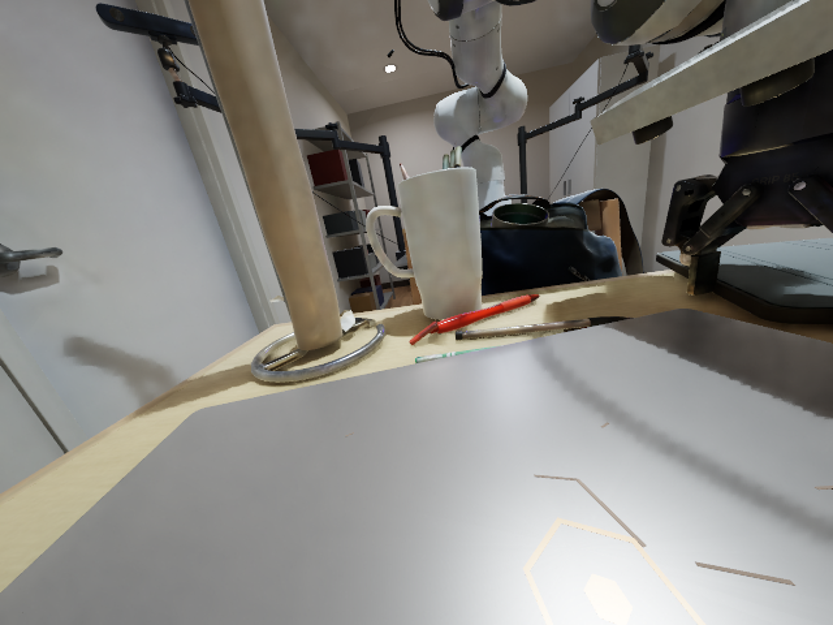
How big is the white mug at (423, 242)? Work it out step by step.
Physical size ≈ 15.0 cm
Edges: (419, 174), (429, 317)
Apparent size = sqrt((429 - 419)^2 + (317 - 174)^2) = 143 px
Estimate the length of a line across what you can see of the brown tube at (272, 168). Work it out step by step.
Physical size ≈ 4.7 cm
Edges: (246, 177), (302, 159)
Apparent size = sqrt((302 - 246)^2 + (177 - 159)^2) = 59 px
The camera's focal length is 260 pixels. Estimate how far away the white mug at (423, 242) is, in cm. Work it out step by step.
Distance = focal length * physical size / apparent size = 260 * 15.0 / 143 = 27.3 cm
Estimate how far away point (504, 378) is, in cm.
14.2
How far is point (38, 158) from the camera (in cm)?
76.3
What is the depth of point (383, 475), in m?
0.097
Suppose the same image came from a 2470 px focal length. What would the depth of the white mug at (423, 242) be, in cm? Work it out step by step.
Distance = focal length * physical size / apparent size = 2470 * 15.0 / 143 = 259.1 cm
